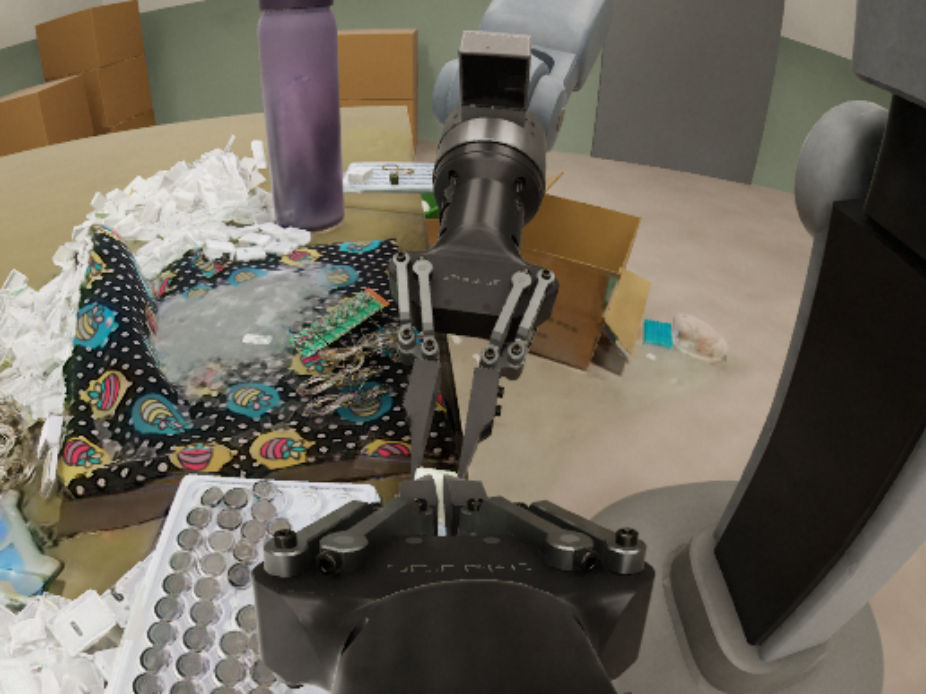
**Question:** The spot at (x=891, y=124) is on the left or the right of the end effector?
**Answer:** right

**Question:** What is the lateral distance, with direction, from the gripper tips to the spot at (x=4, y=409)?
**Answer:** 27.5 cm to the left

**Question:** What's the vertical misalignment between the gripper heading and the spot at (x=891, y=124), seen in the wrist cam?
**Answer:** 21.3 cm up

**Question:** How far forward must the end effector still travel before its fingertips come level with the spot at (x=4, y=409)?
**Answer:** around 5.6 cm

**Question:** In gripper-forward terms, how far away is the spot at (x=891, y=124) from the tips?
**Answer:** around 3.6 cm

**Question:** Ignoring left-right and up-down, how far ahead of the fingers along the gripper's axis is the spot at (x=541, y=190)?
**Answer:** around 10.3 cm

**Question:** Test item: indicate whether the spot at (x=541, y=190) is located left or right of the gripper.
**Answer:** right

